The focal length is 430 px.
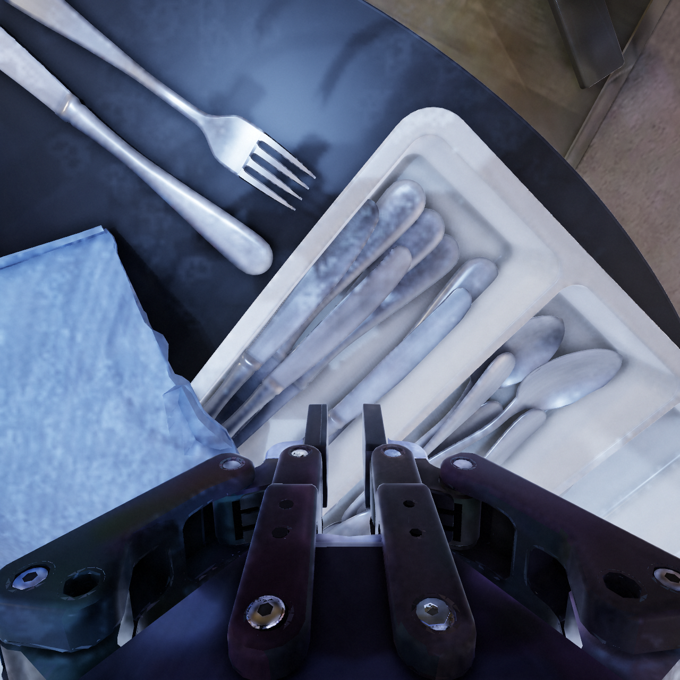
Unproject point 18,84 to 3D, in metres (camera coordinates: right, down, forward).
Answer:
(-0.148, -0.118, 0.199)

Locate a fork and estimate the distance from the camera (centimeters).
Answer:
(238,147), 21.0 centimeters

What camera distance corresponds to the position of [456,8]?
31.69 inches

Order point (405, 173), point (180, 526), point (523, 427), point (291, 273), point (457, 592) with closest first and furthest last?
point (457, 592), point (180, 526), point (291, 273), point (405, 173), point (523, 427)

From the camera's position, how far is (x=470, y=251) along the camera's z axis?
231mm

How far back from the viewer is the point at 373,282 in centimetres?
22.6

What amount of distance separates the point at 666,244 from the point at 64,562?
3.976 feet

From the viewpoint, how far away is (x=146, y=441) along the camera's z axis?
0.652 feet

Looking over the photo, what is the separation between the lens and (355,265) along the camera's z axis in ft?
0.732

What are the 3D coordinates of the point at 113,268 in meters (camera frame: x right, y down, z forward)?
(-0.108, -0.034, 0.206)

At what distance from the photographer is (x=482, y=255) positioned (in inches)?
9.12

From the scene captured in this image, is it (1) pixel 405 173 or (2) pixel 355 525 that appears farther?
(2) pixel 355 525

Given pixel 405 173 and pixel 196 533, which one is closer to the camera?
pixel 196 533

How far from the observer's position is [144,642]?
0.068m

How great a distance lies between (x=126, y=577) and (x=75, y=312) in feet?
0.521

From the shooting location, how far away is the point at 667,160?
906 millimetres

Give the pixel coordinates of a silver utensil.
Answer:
(529, 417)

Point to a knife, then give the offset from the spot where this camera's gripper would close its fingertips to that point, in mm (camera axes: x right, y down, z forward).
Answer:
(26, 74), offset (-142, -153, 26)

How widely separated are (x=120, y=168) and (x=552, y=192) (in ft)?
0.718

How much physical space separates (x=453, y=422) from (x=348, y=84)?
0.187 metres
